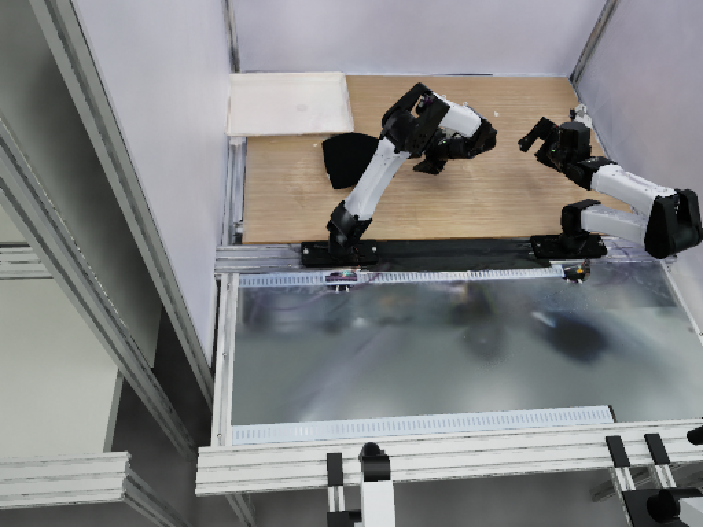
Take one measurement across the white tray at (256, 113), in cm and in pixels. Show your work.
Physical size: about 39.1 cm
Opposite edges: (226, 105), (349, 101)
Size in the image = sqrt((349 - 226)^2 + (105 - 101)^2) = 123 px
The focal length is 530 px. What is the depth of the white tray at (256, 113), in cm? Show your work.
Depth = focal length * physical size / size in the image = 530 * 39.1 / 123 = 168.5 cm
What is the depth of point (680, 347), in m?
1.297
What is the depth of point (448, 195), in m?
1.533
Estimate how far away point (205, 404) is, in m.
1.908
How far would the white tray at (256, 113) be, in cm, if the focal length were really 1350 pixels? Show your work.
Depth = focal length * physical size / size in the image = 1350 * 39.1 / 123 = 429.1 cm
